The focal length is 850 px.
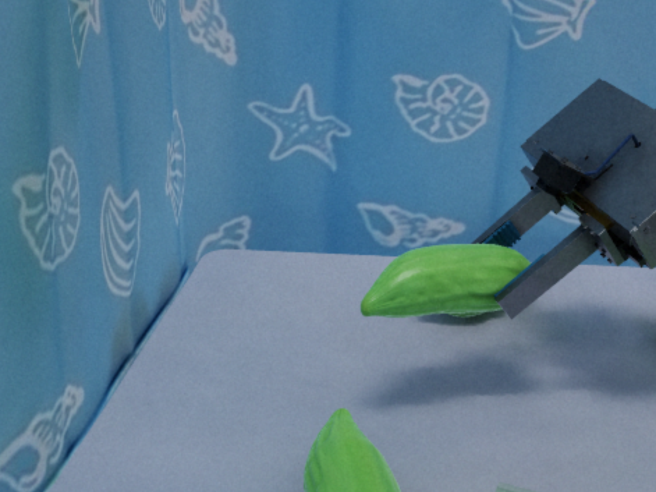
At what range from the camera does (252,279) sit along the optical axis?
2.775 ft

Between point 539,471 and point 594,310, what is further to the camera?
point 594,310

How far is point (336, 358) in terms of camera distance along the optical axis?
2.283 feet

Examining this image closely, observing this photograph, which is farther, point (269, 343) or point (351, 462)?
point (269, 343)

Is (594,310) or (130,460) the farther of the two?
(594,310)

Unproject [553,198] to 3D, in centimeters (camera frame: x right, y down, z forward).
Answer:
(17.1, -3.6, 63.4)

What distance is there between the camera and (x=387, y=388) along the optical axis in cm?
65.3

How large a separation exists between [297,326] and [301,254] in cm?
17.0

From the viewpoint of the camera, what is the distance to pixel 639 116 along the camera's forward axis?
1.960ft

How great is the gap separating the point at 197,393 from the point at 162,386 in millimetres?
29

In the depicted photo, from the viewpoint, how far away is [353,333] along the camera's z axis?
2.419 feet

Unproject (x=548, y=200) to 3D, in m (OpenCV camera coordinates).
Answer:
(0.167, -0.035, 0.633)

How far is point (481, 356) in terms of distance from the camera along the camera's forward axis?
699mm

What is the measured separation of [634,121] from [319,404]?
309 millimetres

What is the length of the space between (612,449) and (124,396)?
1.157 ft

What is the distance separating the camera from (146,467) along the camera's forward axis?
0.563m

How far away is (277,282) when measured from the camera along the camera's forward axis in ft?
2.755
